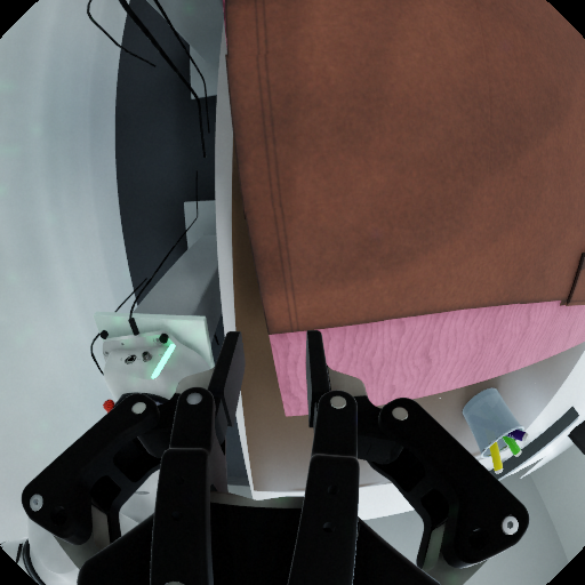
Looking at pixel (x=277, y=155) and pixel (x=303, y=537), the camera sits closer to pixel (x=303, y=537).
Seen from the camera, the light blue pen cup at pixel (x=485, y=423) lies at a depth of 0.33 m.
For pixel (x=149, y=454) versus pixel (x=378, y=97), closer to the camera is pixel (x=149, y=454).
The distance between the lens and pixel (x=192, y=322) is 0.41 m.
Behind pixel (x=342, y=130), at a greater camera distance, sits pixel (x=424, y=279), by 0.04 m.
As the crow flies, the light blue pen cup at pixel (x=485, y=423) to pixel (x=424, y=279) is 0.38 m.
